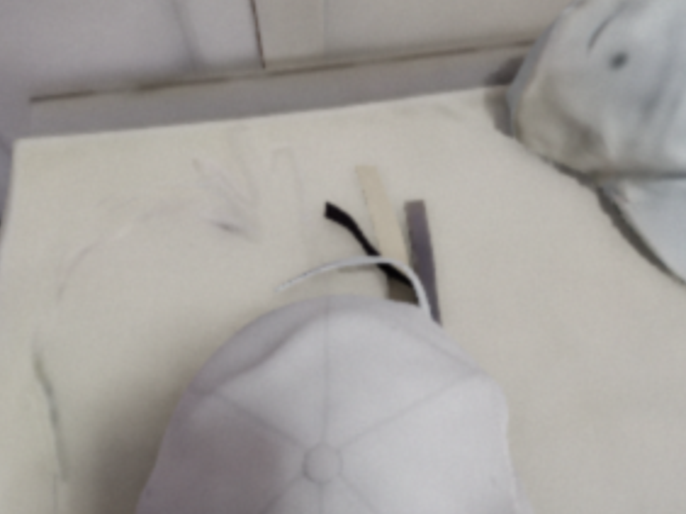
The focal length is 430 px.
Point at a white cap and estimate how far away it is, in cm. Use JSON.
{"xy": [302, 451], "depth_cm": 11.7}
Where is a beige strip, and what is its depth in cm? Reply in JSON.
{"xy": [388, 227], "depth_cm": 34.2}
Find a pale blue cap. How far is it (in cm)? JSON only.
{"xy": [653, 49], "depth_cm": 27.6}
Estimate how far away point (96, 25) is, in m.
0.409
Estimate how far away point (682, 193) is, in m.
0.307
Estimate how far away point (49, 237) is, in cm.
34.7
